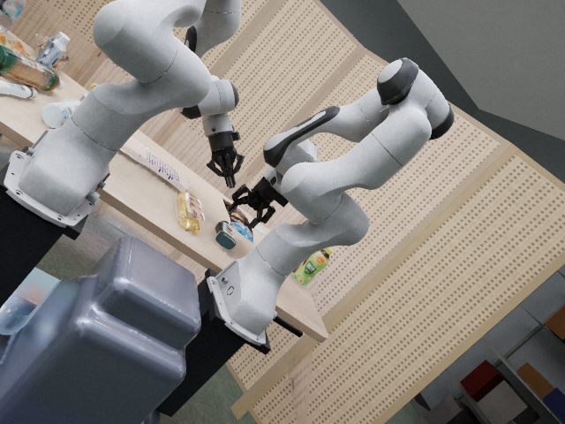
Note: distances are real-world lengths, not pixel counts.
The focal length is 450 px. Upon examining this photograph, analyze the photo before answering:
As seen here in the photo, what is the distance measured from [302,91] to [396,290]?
3.949 feet

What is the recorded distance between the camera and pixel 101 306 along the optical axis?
809 mm

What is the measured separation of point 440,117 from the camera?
3.431 feet

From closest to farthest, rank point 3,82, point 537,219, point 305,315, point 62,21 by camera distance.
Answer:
1. point 3,82
2. point 305,315
3. point 537,219
4. point 62,21

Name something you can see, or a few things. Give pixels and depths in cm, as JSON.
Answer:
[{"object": "small slender white container", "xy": [12, 90], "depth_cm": 110.9}, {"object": "green juice bottle", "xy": [319, 262], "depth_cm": 169.9}, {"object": "gold snack pack", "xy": [192, 222], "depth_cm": 129.6}, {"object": "silver-grey bottle", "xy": [53, 51], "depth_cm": 137.2}, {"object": "long flat packet", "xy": [141, 156], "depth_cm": 143.0}, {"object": "dark bottle", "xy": [228, 241], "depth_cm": 140.3}]

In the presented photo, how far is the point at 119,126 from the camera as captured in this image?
86.6 centimetres

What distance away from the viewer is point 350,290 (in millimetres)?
2008

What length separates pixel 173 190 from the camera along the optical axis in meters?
1.49

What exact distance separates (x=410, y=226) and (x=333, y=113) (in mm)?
938

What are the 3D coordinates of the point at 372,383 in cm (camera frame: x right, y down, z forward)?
(37.9, 72.6, 190.3)

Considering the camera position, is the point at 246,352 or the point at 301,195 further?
the point at 246,352

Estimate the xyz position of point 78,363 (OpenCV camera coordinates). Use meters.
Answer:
(-0.357, 0.264, 0.786)

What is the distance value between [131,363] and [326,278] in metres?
1.36

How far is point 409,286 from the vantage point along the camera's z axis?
1.91 m

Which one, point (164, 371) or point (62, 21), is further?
point (62, 21)

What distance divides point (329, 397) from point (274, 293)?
3.609 feet

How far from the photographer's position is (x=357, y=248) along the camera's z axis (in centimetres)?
205.4

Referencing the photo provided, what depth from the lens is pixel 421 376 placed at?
6.015 feet
